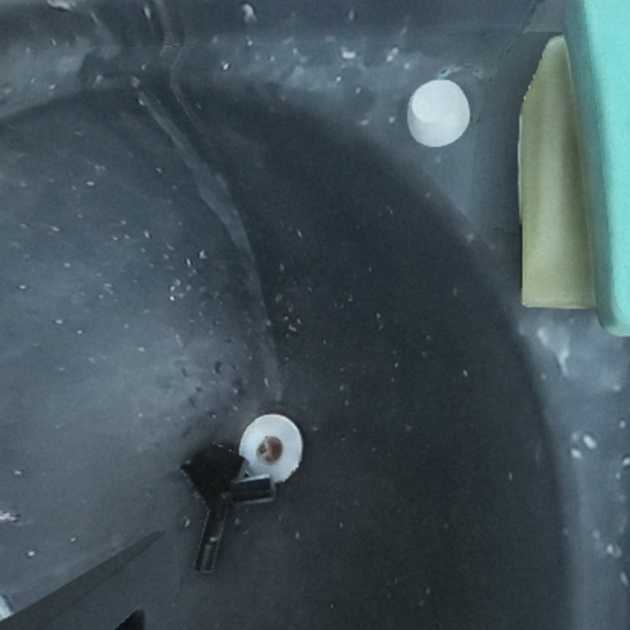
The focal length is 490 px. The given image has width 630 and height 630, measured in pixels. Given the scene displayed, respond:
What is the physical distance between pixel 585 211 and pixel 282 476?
34.6 centimetres

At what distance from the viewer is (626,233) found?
122 mm

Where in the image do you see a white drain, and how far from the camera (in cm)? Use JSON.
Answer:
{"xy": [265, 445], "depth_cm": 44.7}

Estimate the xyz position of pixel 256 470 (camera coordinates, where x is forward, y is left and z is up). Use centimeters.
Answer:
(44.0, 5.0, -13.8)

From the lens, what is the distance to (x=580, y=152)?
0.494ft

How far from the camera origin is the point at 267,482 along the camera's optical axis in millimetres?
407

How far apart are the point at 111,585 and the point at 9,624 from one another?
0.016 metres

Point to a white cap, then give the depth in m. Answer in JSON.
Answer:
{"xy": [426, 115], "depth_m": 0.200}

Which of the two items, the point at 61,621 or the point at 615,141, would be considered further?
the point at 615,141

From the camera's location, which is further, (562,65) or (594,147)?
(562,65)

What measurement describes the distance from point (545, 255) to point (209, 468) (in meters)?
0.350

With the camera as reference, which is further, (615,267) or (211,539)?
(211,539)

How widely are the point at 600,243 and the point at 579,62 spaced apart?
0.186 ft

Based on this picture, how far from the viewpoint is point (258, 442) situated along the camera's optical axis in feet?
1.467

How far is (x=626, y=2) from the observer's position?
132 mm

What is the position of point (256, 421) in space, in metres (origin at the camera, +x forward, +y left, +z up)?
(0.451, 0.051, -0.098)

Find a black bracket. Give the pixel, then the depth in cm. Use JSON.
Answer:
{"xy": [232, 491], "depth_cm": 40.7}

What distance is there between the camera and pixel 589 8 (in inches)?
5.26

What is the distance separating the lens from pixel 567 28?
0.156 meters

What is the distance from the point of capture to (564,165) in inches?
6.27
